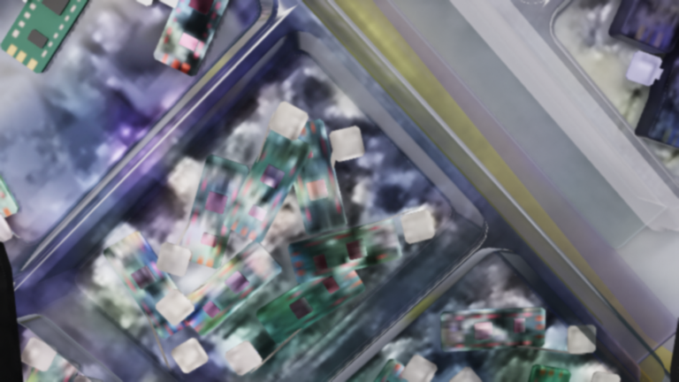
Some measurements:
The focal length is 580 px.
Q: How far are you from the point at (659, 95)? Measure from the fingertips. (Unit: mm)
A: 119 mm
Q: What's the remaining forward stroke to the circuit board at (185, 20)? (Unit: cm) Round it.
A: 7 cm
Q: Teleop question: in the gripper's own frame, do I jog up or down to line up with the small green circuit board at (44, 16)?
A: Up
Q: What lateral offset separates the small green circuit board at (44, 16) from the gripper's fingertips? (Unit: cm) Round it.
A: 7 cm left
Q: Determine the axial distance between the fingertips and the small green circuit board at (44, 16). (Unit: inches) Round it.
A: 3 in
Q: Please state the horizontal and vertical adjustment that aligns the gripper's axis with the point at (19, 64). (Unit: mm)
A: 79 mm left; 34 mm up
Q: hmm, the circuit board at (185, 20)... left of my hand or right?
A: Left
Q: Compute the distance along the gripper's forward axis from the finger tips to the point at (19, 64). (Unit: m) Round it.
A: 0.07 m
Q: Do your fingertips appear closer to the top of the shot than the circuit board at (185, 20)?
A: No
